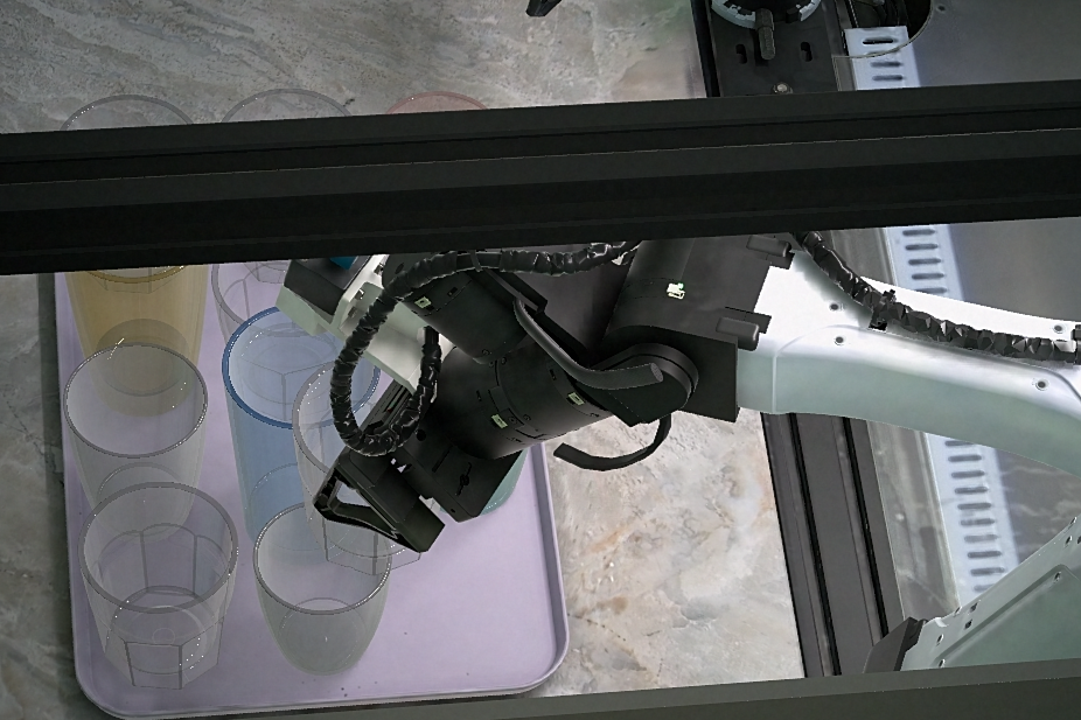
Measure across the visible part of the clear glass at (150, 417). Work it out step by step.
Actual span ~ 7.5 cm
Endpoints: (67, 434), (207, 406)
Span in pixels = sqrt((207 - 67)**2 + (434 - 406)**2) = 143 px
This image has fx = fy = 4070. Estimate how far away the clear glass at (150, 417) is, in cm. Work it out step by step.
Depth = focal length * actual span / span in pixels = 4070 * 7.5 / 143 = 213.5 cm
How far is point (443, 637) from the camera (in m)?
2.209
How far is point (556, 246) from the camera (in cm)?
185.1
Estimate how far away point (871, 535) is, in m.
2.268
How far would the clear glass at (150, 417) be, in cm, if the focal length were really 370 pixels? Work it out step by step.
Depth = focal length * actual span / span in pixels = 370 * 7.5 / 143 = 19.4 cm
